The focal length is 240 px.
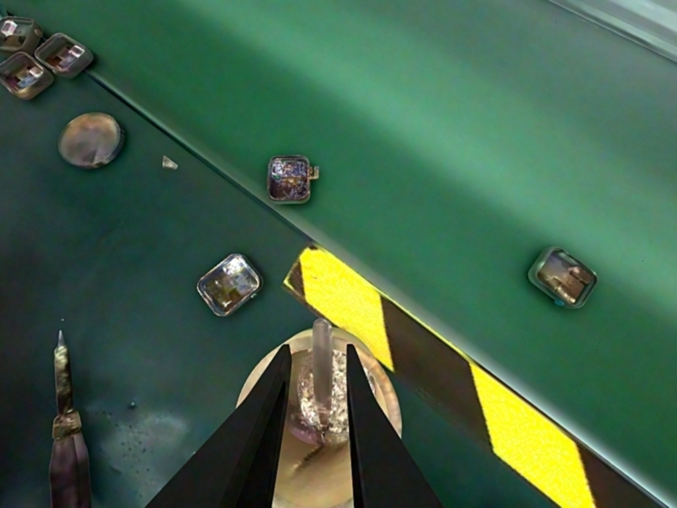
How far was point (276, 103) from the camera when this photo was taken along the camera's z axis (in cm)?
23.6

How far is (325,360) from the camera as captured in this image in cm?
13.1

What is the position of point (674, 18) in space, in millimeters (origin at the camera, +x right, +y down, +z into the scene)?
(357, -251, 255)

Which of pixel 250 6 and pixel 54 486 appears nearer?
pixel 54 486

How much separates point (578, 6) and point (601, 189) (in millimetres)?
213

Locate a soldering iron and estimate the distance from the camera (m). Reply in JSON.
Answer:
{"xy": [70, 456], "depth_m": 0.159}

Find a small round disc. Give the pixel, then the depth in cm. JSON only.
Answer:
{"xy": [93, 148], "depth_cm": 21.7}

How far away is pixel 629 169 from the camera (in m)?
0.22

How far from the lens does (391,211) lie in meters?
0.21

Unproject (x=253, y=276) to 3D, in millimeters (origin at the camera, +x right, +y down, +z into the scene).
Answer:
(-68, 18, 192)

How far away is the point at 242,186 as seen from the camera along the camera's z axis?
218mm

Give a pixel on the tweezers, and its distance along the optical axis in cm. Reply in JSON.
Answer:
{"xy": [322, 337], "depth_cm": 12.4}

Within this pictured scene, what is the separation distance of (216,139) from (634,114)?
1.327ft

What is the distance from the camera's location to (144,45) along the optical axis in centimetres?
25.1

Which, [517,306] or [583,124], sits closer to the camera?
[517,306]

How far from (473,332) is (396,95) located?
0.23 m

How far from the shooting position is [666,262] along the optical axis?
0.665 feet

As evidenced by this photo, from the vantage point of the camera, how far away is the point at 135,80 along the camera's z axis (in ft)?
0.79

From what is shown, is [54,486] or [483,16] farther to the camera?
[483,16]
